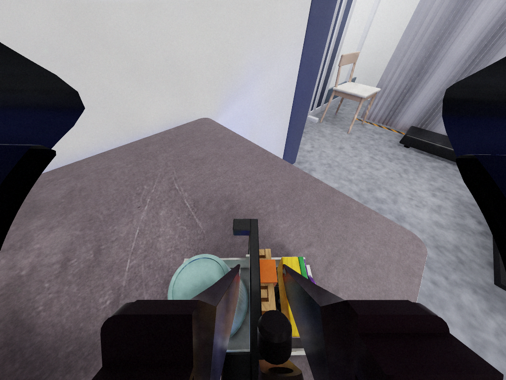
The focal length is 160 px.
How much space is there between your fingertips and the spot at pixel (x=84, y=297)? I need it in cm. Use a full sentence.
The separation between the fingertips and the spot at pixel (x=84, y=297) measures 30.5 cm.
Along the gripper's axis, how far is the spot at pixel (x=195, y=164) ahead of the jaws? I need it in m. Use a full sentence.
Ignoring sideways offset, the spot at pixel (x=195, y=164) is ahead of the fingertips along the approach axis by 0.342 m.
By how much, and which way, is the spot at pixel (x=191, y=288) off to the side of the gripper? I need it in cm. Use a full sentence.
The lateral offset of the spot at pixel (x=191, y=288) from the gripper fingertips is 6.1 cm left.
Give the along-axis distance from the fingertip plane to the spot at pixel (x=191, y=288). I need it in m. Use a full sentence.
Depth-wise, along the approach, the spot at pixel (x=191, y=288) lies in front of the fingers by 0.013 m.
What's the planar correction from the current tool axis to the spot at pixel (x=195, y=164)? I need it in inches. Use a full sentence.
In the gripper's own frame, pointing the fingers straight at the spot at pixel (x=195, y=164) calls for a shift of 6.9 in left and 4.8 in up.
